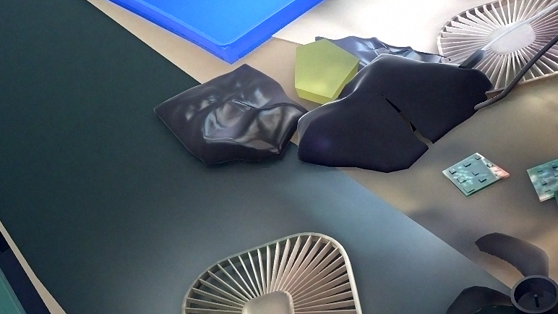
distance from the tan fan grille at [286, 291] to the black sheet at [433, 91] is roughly 255 mm
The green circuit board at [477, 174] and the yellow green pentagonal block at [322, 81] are 233 mm apart.
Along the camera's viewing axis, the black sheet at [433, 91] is 824 mm out.
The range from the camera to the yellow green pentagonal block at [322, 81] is 919 mm.
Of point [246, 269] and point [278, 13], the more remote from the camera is point [278, 13].
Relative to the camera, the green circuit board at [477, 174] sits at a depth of 753 mm.
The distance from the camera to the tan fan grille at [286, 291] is 715 mm.
